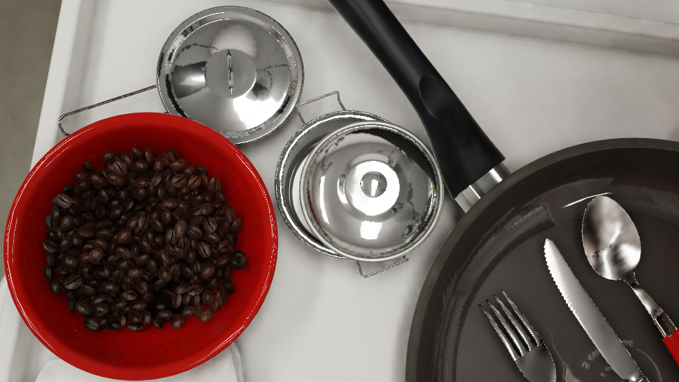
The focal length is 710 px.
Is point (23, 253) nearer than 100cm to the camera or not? Yes
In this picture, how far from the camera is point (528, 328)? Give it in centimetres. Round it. Roughly 47cm
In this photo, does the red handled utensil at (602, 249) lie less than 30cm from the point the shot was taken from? No
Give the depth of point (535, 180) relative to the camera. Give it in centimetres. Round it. Roughly 47cm
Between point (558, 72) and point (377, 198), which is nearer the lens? Point (377, 198)
